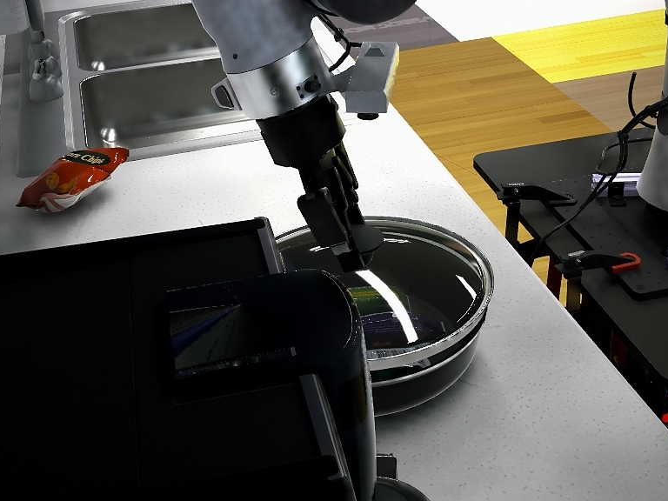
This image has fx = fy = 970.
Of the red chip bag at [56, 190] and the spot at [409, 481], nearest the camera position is the spot at [409, 481].
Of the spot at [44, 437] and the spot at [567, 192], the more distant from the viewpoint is the spot at [567, 192].
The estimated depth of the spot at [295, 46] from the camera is 84.8 cm.
